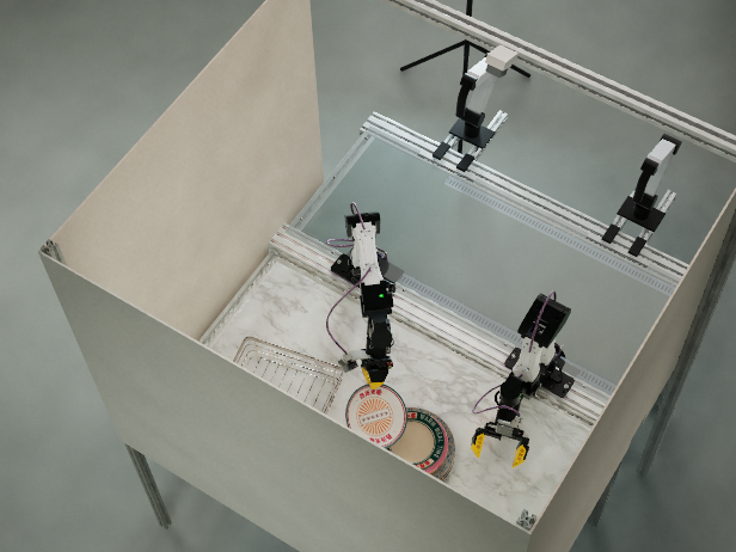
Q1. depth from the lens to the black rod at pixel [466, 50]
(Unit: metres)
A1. approximately 4.98 m

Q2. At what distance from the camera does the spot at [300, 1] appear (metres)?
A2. approximately 3.46 m

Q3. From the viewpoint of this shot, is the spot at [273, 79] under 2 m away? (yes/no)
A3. no

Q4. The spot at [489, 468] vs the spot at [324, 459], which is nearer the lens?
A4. the spot at [324, 459]

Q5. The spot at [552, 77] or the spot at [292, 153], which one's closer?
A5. the spot at [552, 77]

